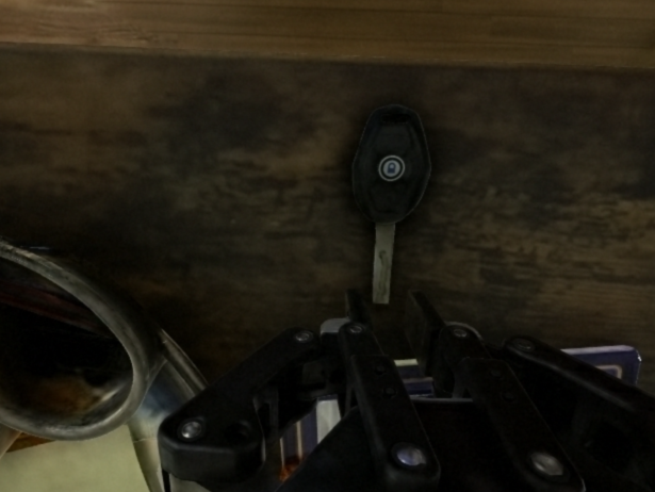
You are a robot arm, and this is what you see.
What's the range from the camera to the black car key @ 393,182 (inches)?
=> 6.2 in
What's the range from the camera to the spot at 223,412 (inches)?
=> 3.3 in
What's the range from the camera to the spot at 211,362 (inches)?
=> 7.2 in
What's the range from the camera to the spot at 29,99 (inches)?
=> 5.9 in
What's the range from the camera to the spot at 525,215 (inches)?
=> 7.1 in
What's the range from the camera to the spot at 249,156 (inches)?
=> 6.4 in
